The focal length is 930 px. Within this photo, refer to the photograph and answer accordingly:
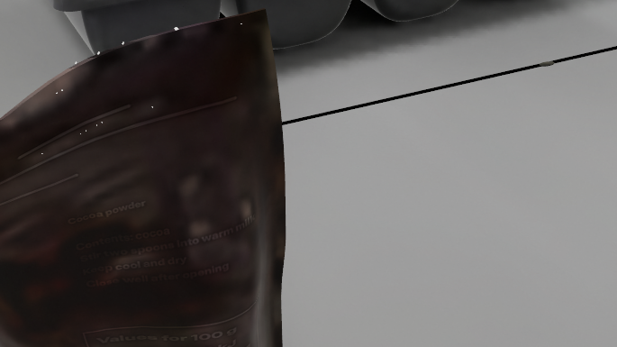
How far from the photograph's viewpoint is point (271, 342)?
420mm

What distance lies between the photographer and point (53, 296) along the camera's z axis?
35.2 cm

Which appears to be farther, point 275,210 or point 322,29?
point 322,29

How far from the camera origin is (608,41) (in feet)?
2.60

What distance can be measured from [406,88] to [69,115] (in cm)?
44.2

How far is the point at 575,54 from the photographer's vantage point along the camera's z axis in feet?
2.54

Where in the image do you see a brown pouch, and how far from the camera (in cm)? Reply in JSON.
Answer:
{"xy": [84, 248], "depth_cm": 34.2}

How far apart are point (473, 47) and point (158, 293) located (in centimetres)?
49.8

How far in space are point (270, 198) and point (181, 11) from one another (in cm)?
37.6

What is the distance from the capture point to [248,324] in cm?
37.7

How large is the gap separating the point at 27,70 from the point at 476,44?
1.242ft

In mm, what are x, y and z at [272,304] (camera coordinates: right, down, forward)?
(-16, 58, 411)

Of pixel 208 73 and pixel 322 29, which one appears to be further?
pixel 322 29

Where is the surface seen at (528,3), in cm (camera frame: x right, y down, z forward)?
(20.4, -15.8, 86.7)

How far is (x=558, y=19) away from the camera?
32.86 inches

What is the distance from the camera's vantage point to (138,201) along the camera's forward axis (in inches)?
13.31

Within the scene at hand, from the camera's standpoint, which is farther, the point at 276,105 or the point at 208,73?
the point at 276,105

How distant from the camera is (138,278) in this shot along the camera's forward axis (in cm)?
35.4
